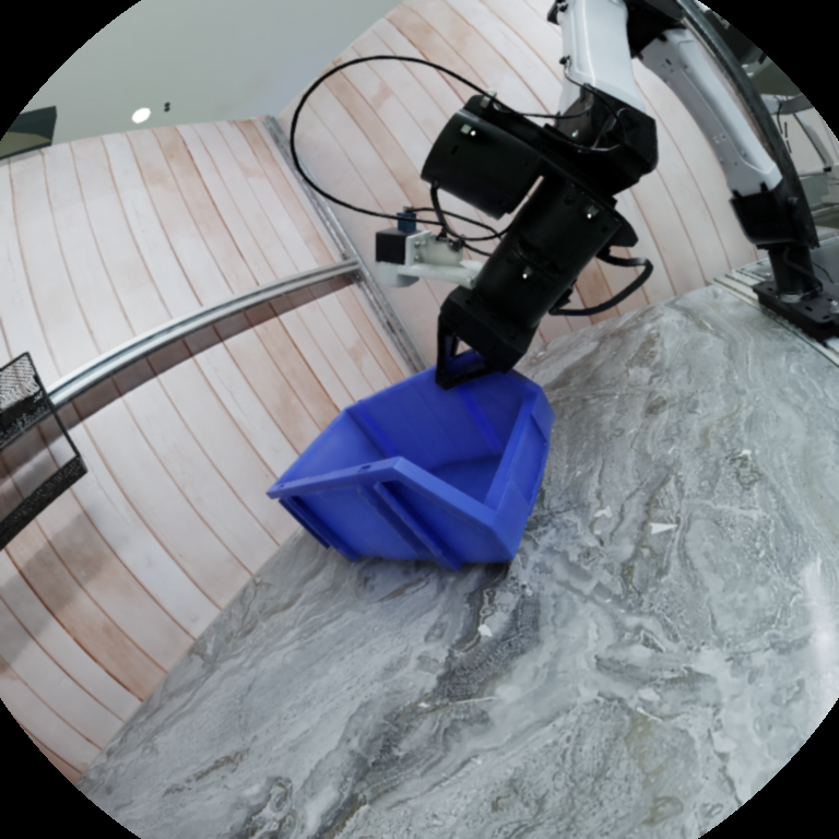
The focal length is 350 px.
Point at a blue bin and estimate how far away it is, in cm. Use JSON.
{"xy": [380, 481], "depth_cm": 20.8}
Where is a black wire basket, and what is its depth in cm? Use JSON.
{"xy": [72, 467], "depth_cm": 22.4}
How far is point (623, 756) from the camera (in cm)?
7.9
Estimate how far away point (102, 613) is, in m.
0.27
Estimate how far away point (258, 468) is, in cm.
52.8
